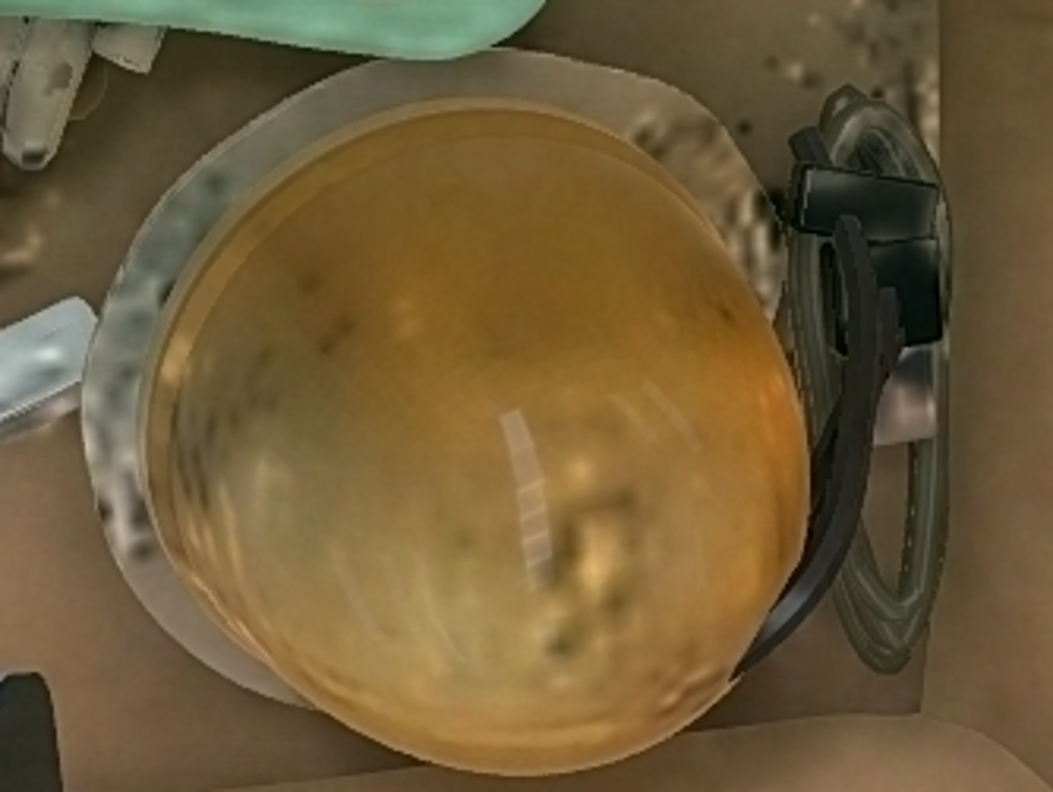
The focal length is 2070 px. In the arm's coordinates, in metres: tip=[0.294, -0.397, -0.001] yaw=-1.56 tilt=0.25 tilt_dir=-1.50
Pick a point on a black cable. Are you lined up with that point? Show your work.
Black cable: pixel (878, 165)
Going straight down, the gripper lands at: (530, 567)
Error right in the picture: about 0.058 m
Error up in the picture: about 0.029 m
Picture right, in the arm's axes = (cos(yaw), sin(yaw)) = (cos(-1.56), sin(-1.56)) = (0.011, -1.000)
Picture up, in the arm's axes = (-sin(yaw), cos(yaw)) = (1.000, 0.011)
Move = error right * picture right + error up * picture up = 0.058 * (0.011, -1.000) + 0.029 * (1.000, 0.011) = (0.030, -0.058) m
Target = tip + move = (0.294, -0.397) + (0.030, -0.058) = (0.324, -0.455) m
Length of the move = sqrt(0.030^2 + (-0.058)^2) = 0.065 m
Lined up (within 0.02 m)? 0.065 >= 0.02, so no
